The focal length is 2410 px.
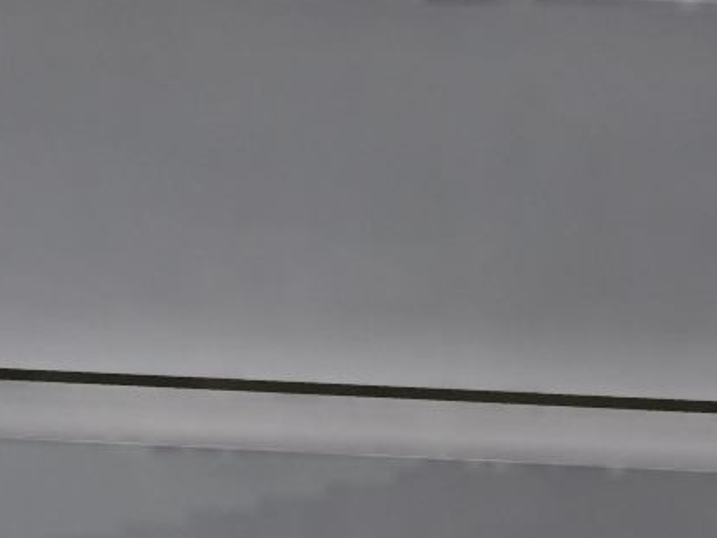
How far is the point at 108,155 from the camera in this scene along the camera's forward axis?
550 mm

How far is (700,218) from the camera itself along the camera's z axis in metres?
0.553

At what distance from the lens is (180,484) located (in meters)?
0.619

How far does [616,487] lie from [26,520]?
15.6 cm

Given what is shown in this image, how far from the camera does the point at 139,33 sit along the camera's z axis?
1.710 feet

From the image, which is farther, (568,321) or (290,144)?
(568,321)

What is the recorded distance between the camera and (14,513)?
63.4 cm

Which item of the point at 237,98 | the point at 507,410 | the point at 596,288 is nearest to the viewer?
the point at 237,98

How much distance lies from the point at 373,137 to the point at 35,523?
6.42 inches

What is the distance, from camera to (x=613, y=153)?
1.770 ft

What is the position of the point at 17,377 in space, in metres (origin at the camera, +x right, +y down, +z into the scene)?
(-0.108, 0.035, 0.766)

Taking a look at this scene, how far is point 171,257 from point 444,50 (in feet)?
0.312

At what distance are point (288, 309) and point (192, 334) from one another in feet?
0.087

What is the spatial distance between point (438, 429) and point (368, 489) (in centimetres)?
2.4

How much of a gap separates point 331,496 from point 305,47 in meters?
0.145

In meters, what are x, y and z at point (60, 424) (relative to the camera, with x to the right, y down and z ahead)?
(-0.076, 0.039, 0.612)

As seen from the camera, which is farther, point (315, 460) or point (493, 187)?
point (315, 460)

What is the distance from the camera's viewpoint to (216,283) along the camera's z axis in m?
0.581

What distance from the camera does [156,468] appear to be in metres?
0.615

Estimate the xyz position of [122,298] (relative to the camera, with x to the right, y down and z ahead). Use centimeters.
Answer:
(-5.8, 0.7, 58.7)

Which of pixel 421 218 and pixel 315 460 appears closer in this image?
pixel 421 218

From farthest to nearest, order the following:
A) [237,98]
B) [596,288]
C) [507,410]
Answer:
[507,410] → [596,288] → [237,98]

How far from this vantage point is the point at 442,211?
557mm
